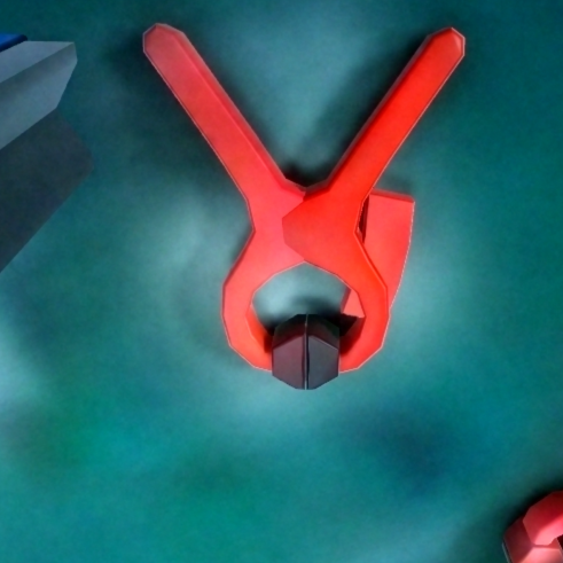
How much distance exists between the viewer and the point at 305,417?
206 mm

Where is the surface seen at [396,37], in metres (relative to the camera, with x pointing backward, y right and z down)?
(-0.170, 0.027, -0.057)

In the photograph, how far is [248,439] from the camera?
8.25 inches

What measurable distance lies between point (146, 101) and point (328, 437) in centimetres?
10.4

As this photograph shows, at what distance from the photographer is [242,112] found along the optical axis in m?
0.18

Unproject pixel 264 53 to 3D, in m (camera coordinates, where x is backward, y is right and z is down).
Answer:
(-0.173, -0.004, -0.053)

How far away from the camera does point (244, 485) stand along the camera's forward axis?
215mm

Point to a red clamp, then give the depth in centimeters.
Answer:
(356, 258), 17.4 centimeters

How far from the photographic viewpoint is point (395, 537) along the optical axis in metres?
0.22

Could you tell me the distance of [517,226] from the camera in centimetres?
18.3

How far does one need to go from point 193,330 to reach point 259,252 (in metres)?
0.04

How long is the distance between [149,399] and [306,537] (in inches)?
2.58

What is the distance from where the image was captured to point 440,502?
0.21m

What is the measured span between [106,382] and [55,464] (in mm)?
33

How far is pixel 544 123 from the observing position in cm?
17.4
